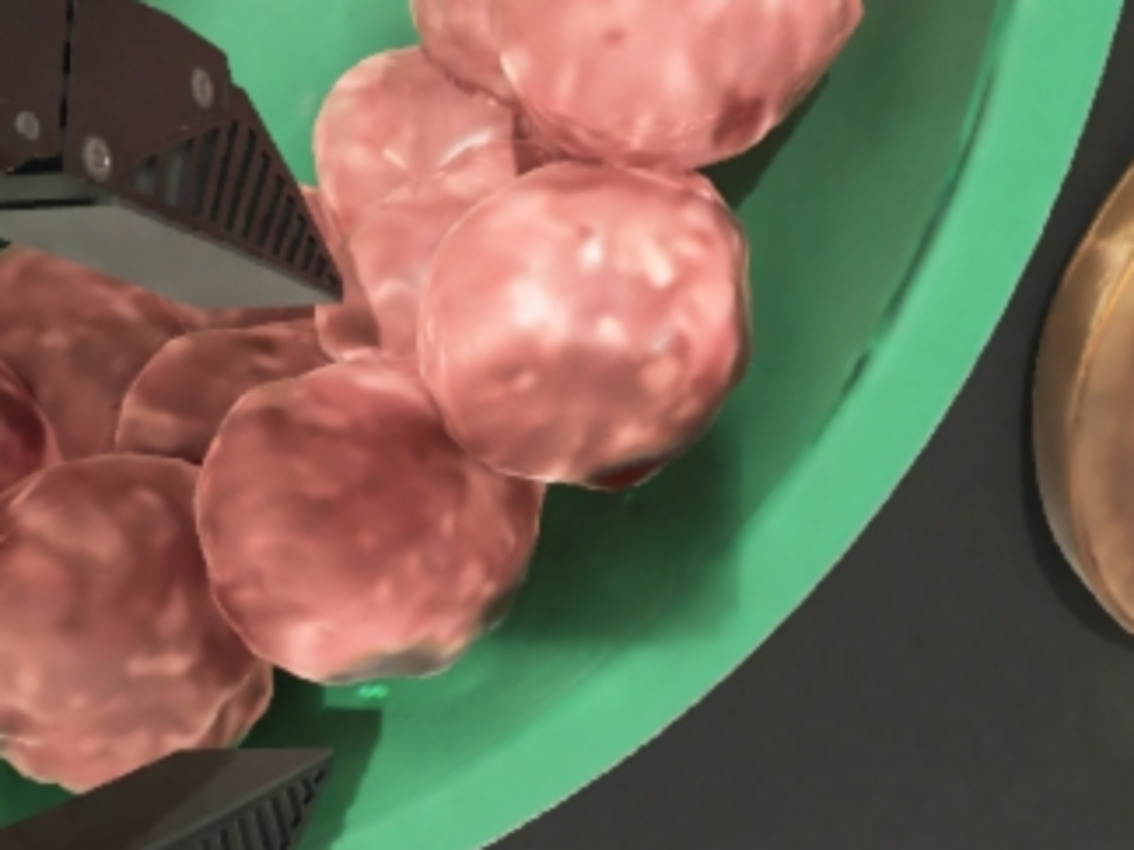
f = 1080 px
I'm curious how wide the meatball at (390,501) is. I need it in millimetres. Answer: roughly 68mm
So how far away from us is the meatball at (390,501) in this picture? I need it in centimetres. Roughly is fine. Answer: roughly 21cm
